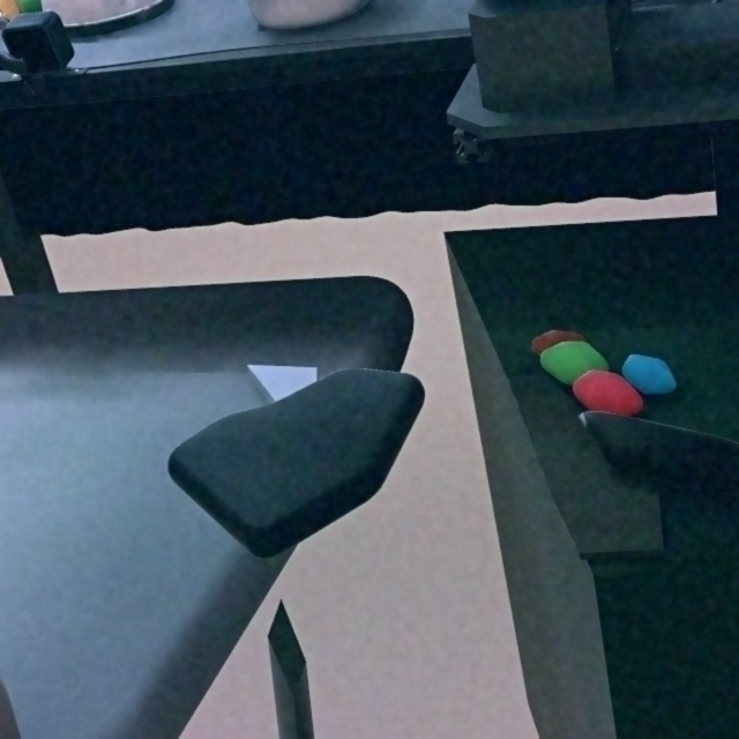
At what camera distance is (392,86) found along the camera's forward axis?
204.8 cm

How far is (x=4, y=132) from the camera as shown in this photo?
220.0 centimetres

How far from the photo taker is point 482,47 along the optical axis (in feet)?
2.968

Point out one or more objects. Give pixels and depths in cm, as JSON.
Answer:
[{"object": "small blue block", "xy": [652, 374], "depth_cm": 101.8}, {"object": "red toy", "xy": [618, 394], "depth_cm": 99.5}]

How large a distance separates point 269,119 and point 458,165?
0.279 metres

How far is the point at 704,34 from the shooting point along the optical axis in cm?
89.0

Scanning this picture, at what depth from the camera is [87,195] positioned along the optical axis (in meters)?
2.262

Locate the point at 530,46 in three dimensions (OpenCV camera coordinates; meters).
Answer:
(0.096, -0.192, 0.891)

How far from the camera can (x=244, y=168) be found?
2.167 metres

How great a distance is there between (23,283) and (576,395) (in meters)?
1.432

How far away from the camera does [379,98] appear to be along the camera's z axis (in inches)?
81.36

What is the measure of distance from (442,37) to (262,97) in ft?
3.206

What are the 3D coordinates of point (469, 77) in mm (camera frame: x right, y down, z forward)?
(66, -192, 986)

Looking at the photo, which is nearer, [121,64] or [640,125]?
[640,125]

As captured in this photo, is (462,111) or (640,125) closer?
(640,125)

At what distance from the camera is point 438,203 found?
2.121 meters

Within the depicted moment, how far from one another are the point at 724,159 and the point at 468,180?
0.848 meters

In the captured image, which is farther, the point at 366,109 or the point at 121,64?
the point at 366,109
